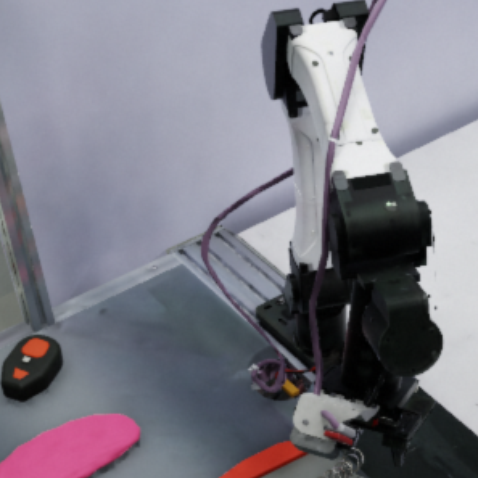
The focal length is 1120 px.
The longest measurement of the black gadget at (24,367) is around 0.09m.
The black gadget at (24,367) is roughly 0.07m across.
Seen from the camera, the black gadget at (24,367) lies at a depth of 1.35m.
